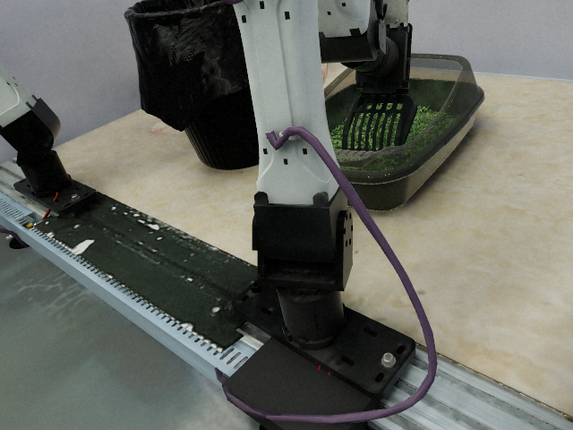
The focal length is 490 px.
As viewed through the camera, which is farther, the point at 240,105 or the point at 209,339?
the point at 240,105

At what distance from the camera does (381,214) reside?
667 millimetres

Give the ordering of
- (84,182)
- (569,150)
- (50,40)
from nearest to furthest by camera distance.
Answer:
(569,150) → (84,182) → (50,40)

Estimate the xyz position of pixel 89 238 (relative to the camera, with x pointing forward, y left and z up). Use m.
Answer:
(0.755, 0.297, -0.036)

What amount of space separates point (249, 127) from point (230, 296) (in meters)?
0.335

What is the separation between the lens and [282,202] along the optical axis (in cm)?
41.2

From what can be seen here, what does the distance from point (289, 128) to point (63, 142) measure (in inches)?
38.74

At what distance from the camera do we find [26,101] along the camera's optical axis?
785mm

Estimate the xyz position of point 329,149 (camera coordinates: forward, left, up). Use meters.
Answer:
(0.413, -0.036, 0.056)

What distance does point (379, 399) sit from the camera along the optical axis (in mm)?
413

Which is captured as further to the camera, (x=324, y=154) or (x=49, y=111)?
(x=49, y=111)

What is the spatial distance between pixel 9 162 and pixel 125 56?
37.7cm

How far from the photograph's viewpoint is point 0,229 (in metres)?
0.866

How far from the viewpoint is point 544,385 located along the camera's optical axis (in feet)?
1.347

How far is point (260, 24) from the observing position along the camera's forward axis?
13.80 inches

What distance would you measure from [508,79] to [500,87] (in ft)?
0.148

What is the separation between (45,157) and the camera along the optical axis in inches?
32.93

